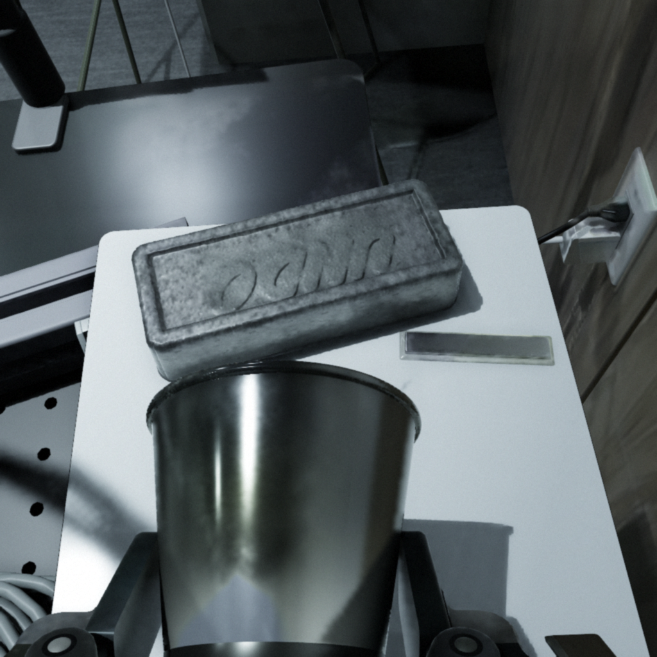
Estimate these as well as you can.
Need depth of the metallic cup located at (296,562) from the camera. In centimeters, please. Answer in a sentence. From where the picture was taken, the metallic cup located at (296,562) is about 13.1 centimeters away.
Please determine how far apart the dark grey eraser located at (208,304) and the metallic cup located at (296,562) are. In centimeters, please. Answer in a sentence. Going straight from the dark grey eraser located at (208,304) to the metallic cup located at (296,562) covers 14.0 centimeters.
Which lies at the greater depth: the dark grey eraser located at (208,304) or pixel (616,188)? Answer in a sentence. Checking the dark grey eraser located at (208,304) against pixel (616,188), the farther from the camera turns out to be pixel (616,188).
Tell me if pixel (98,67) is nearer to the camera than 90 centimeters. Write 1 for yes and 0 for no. 0
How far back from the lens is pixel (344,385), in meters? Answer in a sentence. Looking through the camera, pixel (344,385) is about 0.148 meters away.
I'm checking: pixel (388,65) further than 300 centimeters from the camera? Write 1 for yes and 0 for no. 0
